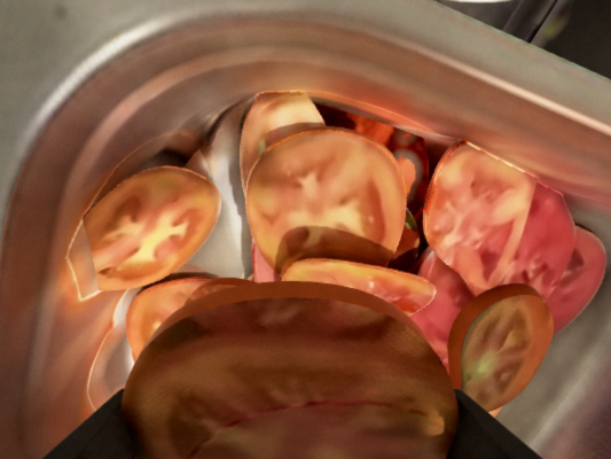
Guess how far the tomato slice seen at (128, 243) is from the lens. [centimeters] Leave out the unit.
15.6
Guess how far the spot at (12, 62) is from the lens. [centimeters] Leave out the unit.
8.2
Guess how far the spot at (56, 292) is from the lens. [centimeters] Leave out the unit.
13.0
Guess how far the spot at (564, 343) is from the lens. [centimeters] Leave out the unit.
23.0
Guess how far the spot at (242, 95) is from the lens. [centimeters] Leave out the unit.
15.9
